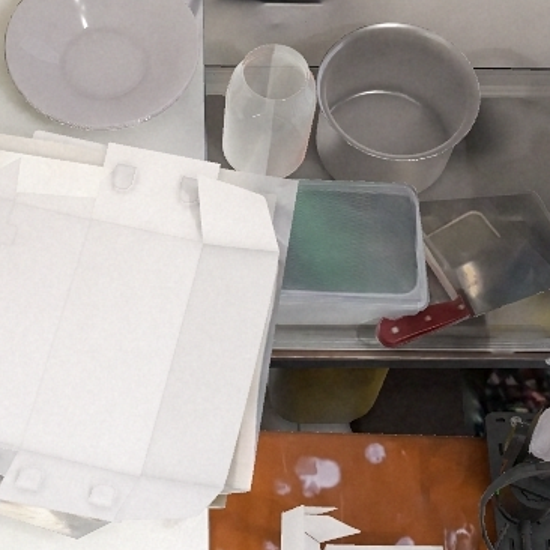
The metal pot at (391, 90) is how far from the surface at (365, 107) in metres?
~0.04 metres
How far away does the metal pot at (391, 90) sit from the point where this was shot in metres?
~1.77 metres
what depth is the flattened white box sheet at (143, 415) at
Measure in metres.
~1.33 metres
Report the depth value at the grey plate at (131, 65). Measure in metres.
~1.58 metres
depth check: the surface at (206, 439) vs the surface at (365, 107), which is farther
the surface at (365, 107)
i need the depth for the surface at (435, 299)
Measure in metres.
~1.66 metres
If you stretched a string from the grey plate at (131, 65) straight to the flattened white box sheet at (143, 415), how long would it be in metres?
~0.45 metres
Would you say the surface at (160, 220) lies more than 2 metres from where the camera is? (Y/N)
N
